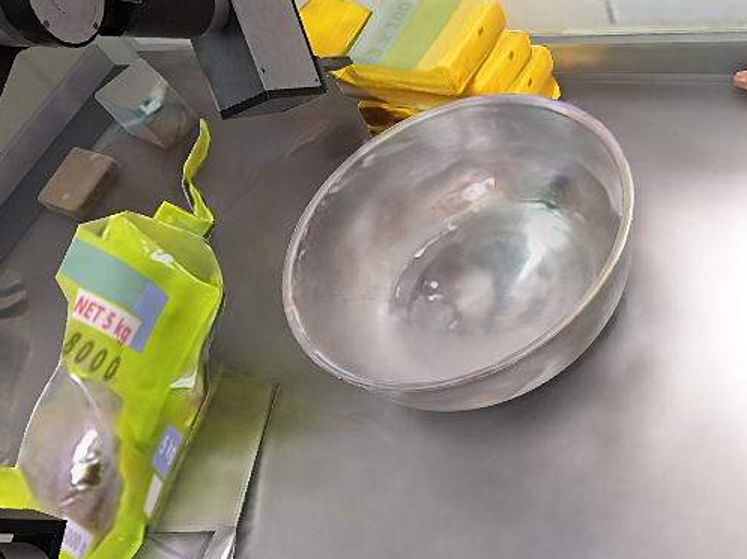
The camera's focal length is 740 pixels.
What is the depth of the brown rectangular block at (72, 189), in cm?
104.8
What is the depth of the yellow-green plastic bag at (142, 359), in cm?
65.4
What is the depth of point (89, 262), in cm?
64.1
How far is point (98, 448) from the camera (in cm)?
67.3
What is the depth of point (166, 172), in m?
0.99
